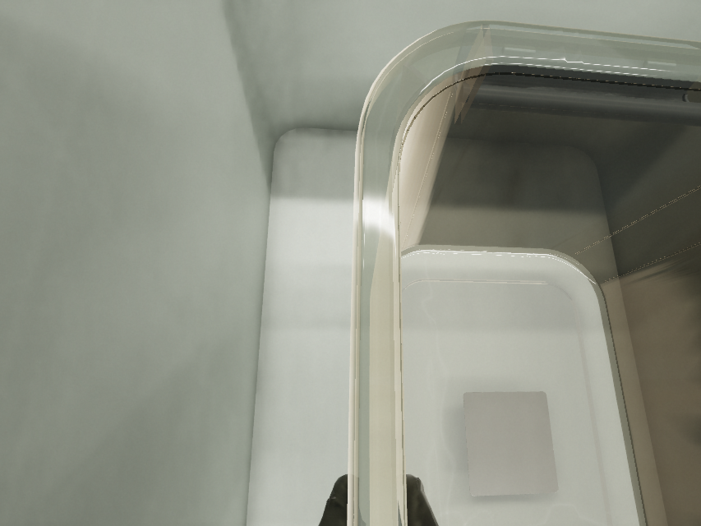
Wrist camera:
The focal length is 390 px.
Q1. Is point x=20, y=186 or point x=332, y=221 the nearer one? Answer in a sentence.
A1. Pretty sure it's point x=20, y=186.

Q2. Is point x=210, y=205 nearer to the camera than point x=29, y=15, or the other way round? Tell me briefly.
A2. Looks like point x=29, y=15.

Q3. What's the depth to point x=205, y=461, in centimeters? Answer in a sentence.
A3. That's 14.0 cm.

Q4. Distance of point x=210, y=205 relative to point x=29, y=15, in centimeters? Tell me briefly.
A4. Somewhere around 7.9 cm.

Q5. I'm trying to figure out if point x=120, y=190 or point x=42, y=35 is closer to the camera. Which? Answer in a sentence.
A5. Point x=42, y=35 is closer.

